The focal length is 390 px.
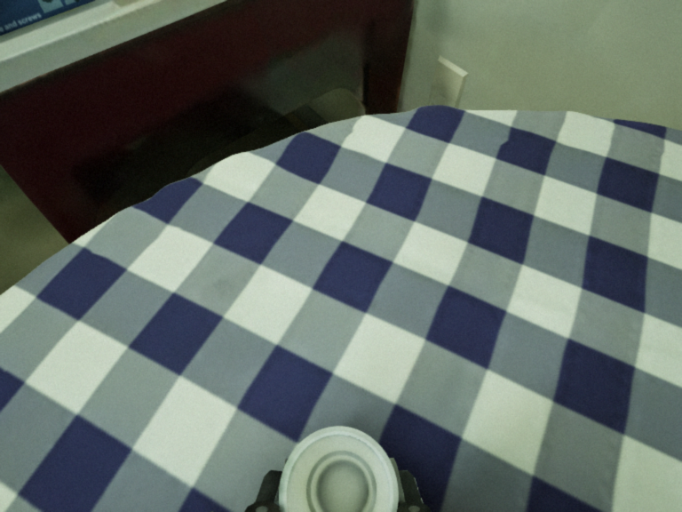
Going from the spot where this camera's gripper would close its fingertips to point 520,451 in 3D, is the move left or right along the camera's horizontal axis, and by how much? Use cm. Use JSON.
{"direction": "right", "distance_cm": 10.1}

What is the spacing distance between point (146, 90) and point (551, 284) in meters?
0.514

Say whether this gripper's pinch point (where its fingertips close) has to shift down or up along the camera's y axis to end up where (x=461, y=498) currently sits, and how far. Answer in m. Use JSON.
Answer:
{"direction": "down", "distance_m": 0.023}

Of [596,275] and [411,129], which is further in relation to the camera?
[411,129]

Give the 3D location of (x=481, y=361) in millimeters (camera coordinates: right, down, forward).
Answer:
(87, 65, 244)

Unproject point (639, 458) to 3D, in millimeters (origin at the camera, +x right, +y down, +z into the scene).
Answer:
(165, 111, 217)

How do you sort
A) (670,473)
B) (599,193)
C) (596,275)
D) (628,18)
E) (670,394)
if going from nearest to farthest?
(670,473), (670,394), (596,275), (599,193), (628,18)

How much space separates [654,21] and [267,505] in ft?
2.112

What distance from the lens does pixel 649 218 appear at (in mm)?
298

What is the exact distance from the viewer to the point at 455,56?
0.733m

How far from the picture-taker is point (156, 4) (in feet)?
1.476

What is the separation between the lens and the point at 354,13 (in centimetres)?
64.1

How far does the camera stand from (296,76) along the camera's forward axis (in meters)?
0.650

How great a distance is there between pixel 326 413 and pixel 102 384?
0.136 metres

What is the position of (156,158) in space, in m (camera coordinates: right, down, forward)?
(-0.274, -0.144, 0.585)

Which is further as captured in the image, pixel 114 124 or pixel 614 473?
pixel 114 124

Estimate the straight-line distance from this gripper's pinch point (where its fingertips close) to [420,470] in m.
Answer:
0.053

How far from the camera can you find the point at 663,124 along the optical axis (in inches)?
20.79

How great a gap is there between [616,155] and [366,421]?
0.300m

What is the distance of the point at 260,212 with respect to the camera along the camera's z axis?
0.987 ft

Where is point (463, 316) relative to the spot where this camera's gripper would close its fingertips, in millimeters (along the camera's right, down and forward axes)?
(81, -64, 71)

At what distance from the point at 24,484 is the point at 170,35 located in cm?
47.4

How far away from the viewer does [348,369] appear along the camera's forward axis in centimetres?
24.1

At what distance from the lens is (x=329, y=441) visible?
6.61 inches

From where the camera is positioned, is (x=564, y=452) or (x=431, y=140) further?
(x=431, y=140)

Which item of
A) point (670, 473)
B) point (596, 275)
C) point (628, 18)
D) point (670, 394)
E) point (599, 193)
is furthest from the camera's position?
point (628, 18)

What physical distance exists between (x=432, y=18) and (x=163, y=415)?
30.50 inches
